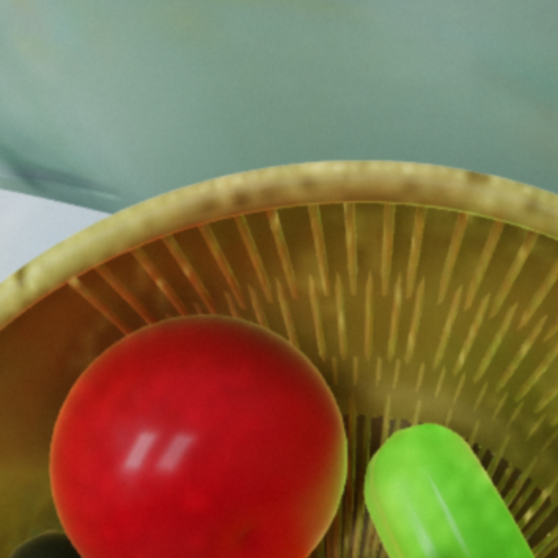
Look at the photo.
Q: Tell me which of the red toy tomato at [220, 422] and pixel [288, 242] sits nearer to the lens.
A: The red toy tomato at [220, 422] is nearer the lens.
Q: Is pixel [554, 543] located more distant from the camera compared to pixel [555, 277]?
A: yes
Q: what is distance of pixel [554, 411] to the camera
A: Maybe 0.138 meters.
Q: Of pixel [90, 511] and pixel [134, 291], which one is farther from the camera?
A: Pixel [134, 291], by depth.
